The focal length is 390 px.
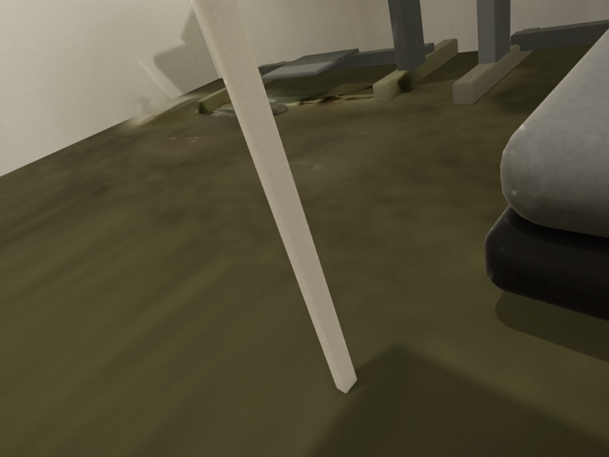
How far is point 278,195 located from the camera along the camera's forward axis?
249mm

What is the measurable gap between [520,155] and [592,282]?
0.103m

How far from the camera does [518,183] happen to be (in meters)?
0.286

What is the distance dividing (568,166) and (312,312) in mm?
204

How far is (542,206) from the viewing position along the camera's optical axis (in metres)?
0.280

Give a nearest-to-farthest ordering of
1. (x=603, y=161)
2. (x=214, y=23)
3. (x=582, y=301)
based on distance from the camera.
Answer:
1. (x=214, y=23)
2. (x=603, y=161)
3. (x=582, y=301)

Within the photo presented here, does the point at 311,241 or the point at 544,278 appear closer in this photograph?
the point at 311,241

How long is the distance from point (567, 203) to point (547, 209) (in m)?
0.014

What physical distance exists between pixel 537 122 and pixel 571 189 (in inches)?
2.19

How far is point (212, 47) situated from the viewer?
208 mm

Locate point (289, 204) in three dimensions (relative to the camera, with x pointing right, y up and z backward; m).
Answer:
(-0.010, 0.016, -0.257)

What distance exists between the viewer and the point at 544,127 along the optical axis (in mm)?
273

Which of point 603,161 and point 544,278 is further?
point 544,278

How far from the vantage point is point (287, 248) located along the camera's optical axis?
0.909 feet

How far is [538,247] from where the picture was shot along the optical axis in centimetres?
30.1

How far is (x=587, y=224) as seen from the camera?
0.268m

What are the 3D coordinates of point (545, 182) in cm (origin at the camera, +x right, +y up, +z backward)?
(16.6, 3.2, -26.9)
